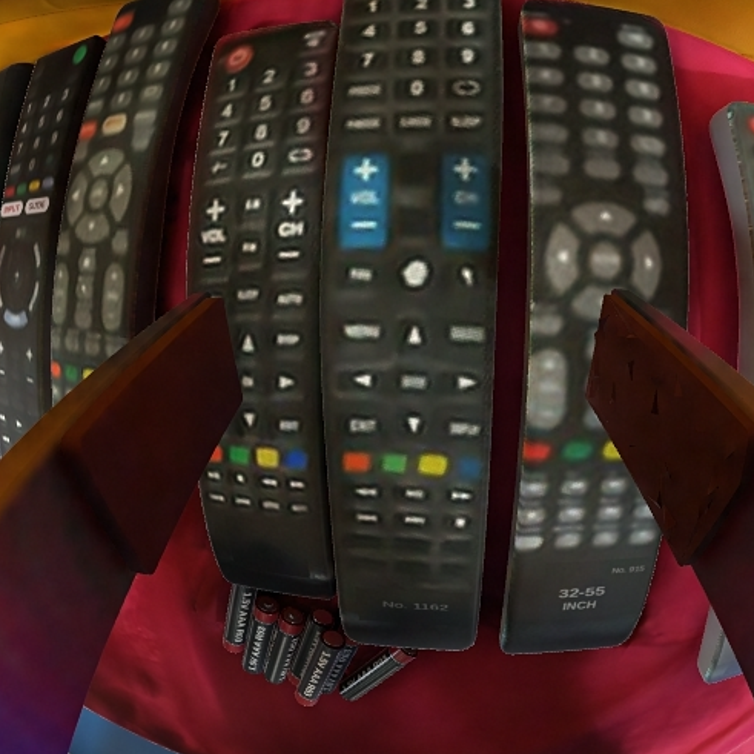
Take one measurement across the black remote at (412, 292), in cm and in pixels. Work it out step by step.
Physical span ≈ 4.3 cm
Endpoints: (321, 289), (497, 296)
Span in the image = √((497 − 321)² + (296 − 289)²) = 176 px
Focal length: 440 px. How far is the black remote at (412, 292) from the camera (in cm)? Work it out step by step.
Depth = focal length × physical span / span in the image = 440 × 4.3 / 176 = 10.8 cm
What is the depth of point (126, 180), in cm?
10.2
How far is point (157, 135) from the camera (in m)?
0.099
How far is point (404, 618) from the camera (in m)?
0.124
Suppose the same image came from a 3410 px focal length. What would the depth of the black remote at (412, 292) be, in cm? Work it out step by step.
Depth = focal length × physical span / span in the image = 3410 × 4.3 / 176 = 83.3 cm
